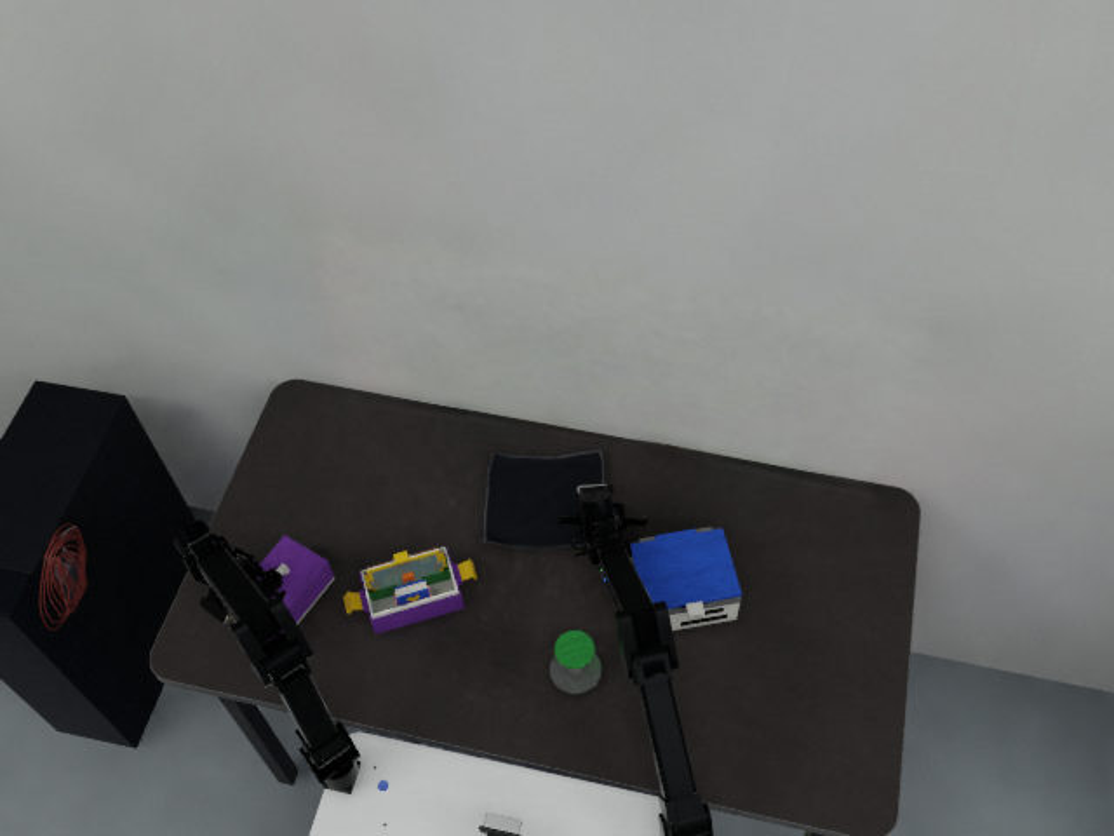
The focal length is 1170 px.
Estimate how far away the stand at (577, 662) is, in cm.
220.0
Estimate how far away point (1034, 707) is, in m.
2.88
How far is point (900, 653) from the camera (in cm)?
218.1
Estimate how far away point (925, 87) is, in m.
1.61
